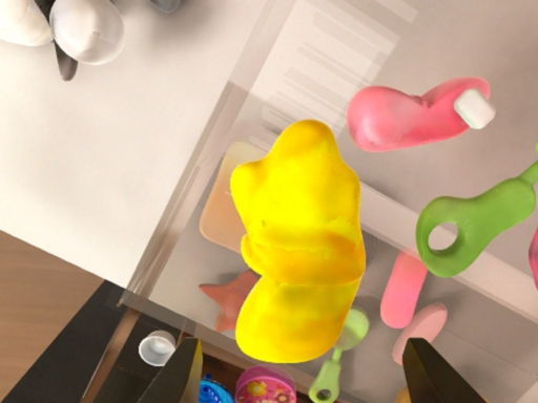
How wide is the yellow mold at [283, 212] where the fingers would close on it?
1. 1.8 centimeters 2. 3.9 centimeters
2.

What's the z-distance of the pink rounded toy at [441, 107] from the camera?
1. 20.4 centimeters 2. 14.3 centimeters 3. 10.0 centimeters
3.

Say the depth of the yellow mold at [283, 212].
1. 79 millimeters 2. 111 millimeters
2.

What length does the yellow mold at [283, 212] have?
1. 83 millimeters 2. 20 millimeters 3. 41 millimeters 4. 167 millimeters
1.

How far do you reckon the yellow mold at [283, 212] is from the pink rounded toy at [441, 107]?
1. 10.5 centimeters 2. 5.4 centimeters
2.

